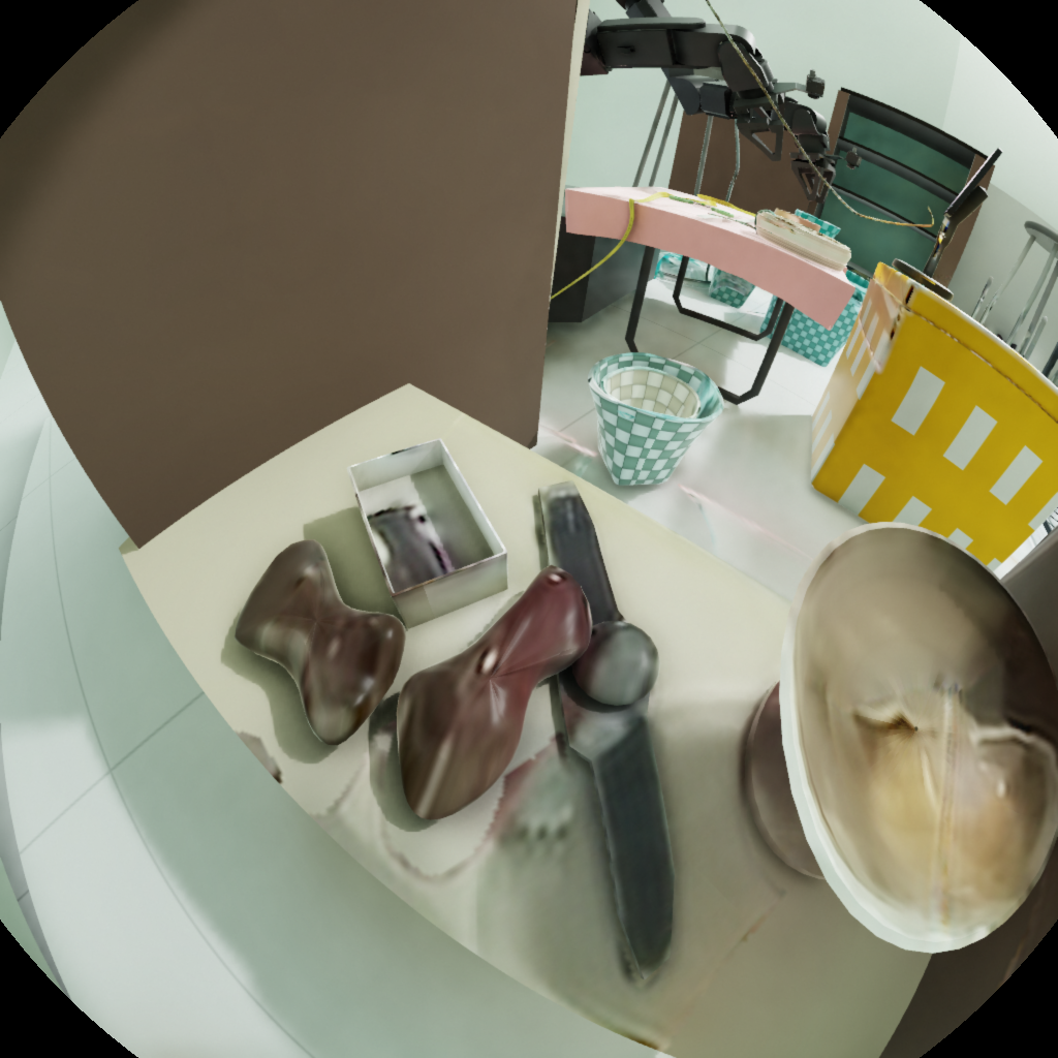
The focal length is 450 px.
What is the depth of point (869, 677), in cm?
13.5
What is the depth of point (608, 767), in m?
0.154
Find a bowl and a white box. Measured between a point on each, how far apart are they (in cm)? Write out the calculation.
Bowl: at (957, 683), depth ≈ 13.1 cm
White box: at (427, 506), depth ≈ 22.1 cm
Offset in the image plane ≈ 25.7 cm
Depth offset = 22.1 − 13.1 = 9.0 cm
Distance = √(offset in the image plane² + depth offset²) = √(25.7² + 9.0²) = 27.2 cm
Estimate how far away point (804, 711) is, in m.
0.111
